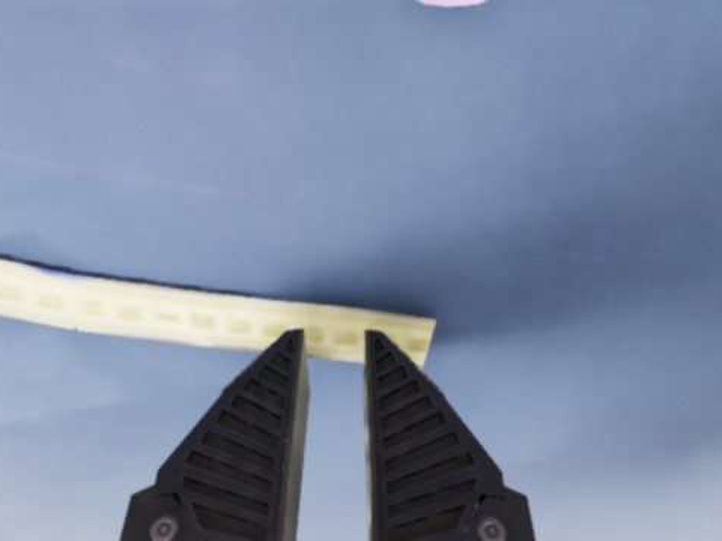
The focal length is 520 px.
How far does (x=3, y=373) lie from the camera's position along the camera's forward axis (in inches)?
6.34

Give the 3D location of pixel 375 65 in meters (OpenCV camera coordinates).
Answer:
(0.003, -0.039, 0.099)

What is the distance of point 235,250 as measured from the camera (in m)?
0.129

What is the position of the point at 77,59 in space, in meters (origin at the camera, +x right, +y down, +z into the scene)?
(-0.053, -0.039, 0.097)

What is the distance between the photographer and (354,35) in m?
0.095

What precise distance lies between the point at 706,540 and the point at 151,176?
0.990ft

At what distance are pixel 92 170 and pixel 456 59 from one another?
0.261ft

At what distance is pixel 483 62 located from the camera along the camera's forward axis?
0.099 meters

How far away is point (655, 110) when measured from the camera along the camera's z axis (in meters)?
0.106

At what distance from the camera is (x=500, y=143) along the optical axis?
0.110 metres

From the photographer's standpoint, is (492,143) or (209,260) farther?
(209,260)

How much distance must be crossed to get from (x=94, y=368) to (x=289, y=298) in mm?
70

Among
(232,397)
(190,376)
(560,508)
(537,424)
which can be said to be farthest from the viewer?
(560,508)

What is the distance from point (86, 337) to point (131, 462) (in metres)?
0.074

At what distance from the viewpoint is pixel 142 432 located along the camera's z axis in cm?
18.5

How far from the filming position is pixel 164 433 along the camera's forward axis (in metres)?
0.186

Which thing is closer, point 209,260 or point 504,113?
point 504,113

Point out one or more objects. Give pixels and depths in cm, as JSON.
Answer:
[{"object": "yellow measuring tape", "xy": [262, 317], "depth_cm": 14.2}]
